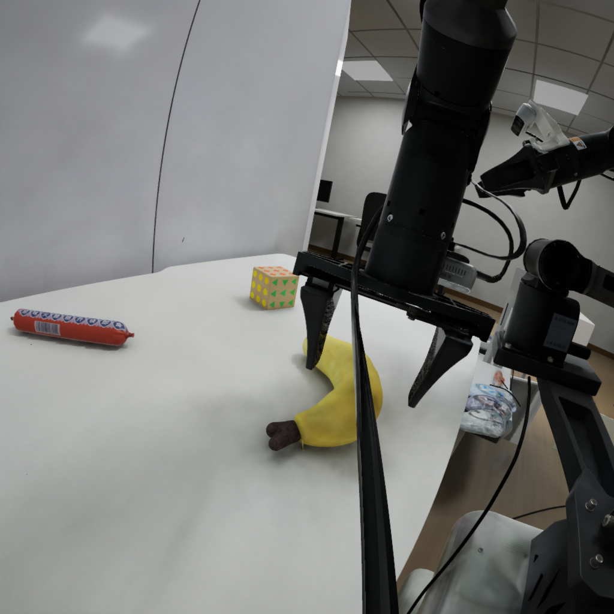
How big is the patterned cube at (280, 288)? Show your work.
Actual span ≈ 7.7 cm
Endpoints: (251, 285), (296, 291)
Apparent span = √((296 - 251)² + (291 - 285)²) = 45 px
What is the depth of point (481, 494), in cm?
101.5
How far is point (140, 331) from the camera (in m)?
0.358
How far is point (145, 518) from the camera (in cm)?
14.7
